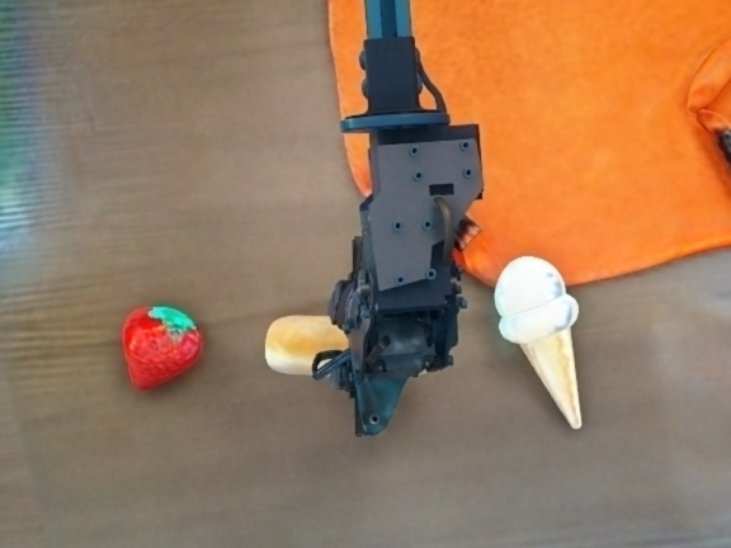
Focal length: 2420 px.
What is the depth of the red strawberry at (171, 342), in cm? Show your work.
True size ≈ 4.0 cm
Edge pixels: (125, 353), (201, 336)
Size in the image = sqrt((201 - 125)^2 + (353 - 336)^2) = 78 px
Distance from the camera = focal length * true size / size in the image = 2420 * 4.0 / 78 = 124.1 cm
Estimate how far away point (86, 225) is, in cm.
129.9
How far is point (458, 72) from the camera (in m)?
1.318
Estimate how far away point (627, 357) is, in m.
1.304
